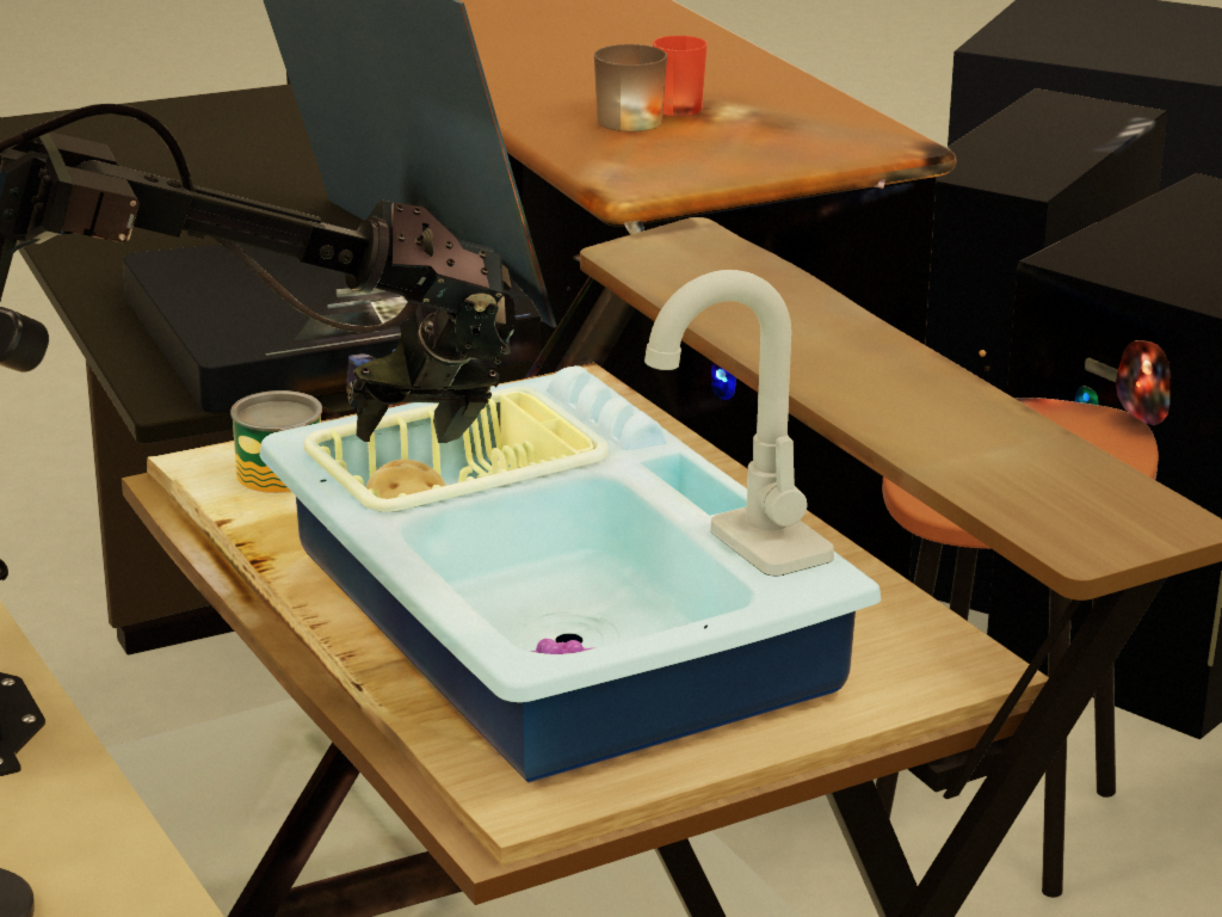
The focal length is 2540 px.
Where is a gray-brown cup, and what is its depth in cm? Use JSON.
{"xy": [618, 93], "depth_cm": 269.4}
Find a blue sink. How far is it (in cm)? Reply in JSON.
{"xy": [687, 639], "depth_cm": 150.0}
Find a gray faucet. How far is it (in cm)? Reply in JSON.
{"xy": [763, 496], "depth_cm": 159.3}
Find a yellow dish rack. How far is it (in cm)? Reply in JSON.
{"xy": [531, 451], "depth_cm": 175.3}
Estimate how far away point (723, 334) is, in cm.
188.8
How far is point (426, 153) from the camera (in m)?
2.423
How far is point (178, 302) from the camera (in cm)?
231.9
